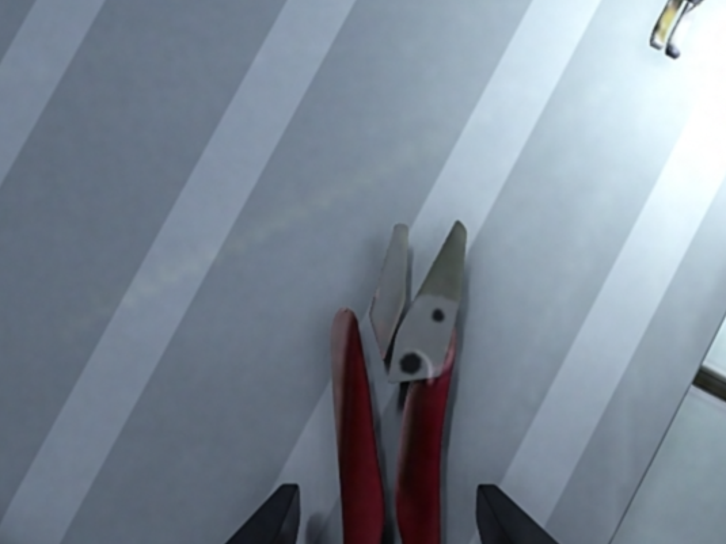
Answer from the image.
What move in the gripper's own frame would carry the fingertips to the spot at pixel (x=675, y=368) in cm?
8.0 centimeters right, 2.8 centimeters up and 1.4 centimeters forward

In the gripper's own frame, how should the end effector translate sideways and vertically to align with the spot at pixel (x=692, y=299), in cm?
8.5 centimeters right and 4.7 centimeters up

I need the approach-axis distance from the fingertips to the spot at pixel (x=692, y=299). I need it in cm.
~1.8 centimeters

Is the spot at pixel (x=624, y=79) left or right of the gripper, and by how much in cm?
6.7 centimeters right

